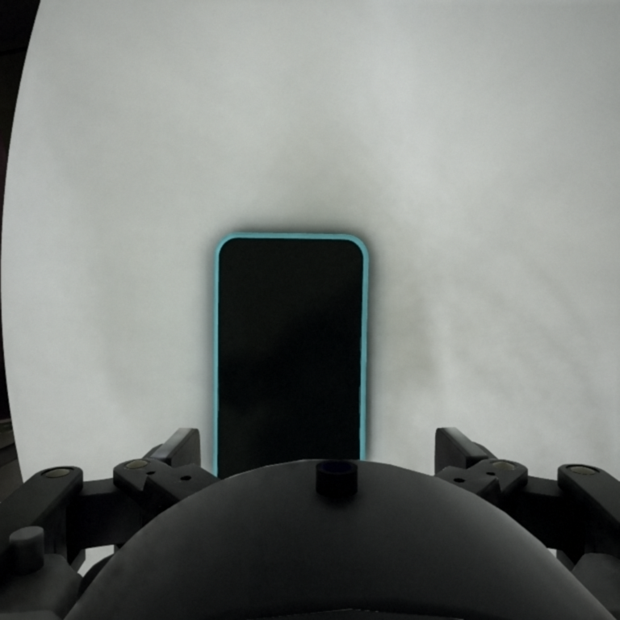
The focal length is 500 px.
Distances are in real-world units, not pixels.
- the spot at pixel [436, 535] → the spot at pixel [442, 197] length: 21.2 cm.
- range to the spot at pixel [559, 477]: 13.0 cm.
- the spot at pixel [474, 136] camera range: 23.5 cm.
- the spot at pixel [23, 13] observed depth: 92.2 cm.
- nearest pick (the spot at pixel [157, 151], the spot at pixel [436, 535]): The spot at pixel [436, 535].
- dist the spot at pixel [559, 477] to the spot at pixel [23, 13]: 115.0 cm.
